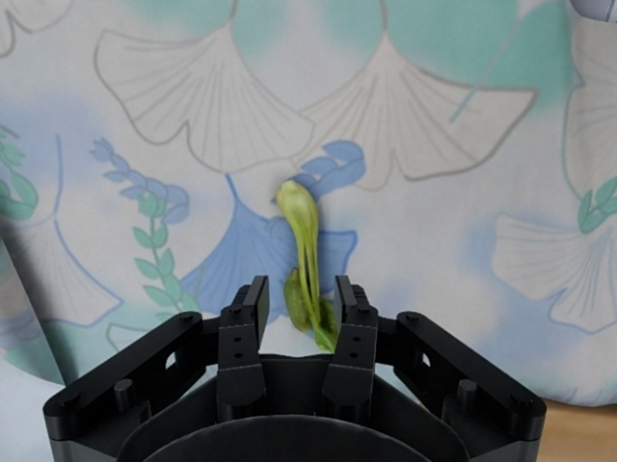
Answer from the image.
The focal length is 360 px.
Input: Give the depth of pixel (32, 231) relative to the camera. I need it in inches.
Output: Maybe 9.7 inches.
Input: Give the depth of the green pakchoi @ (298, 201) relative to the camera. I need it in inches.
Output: Maybe 8.6 inches.
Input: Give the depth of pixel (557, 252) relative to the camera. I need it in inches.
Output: Maybe 8.6 inches.
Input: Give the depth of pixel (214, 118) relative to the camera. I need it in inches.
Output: Maybe 8.7 inches.
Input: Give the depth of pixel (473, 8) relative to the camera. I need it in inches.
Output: Maybe 7.5 inches.
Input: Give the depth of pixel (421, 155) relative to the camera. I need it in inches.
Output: Maybe 8.7 inches.
